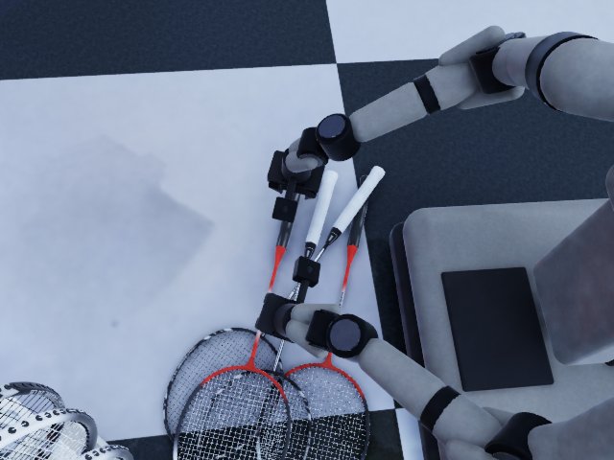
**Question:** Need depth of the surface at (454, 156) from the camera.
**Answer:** 1366 mm

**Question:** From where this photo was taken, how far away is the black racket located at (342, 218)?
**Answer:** 1235 mm

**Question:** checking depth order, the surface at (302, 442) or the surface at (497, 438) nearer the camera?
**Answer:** The surface at (497, 438)

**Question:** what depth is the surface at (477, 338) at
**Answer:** 988 mm

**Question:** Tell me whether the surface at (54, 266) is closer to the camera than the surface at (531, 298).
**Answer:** No

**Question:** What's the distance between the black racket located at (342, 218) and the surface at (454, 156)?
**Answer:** 321 mm

